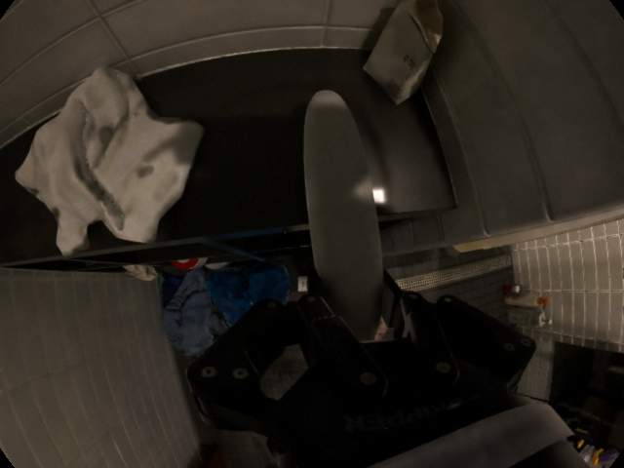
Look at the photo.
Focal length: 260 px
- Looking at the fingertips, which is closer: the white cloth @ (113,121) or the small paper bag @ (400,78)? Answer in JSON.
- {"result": "small paper bag"}
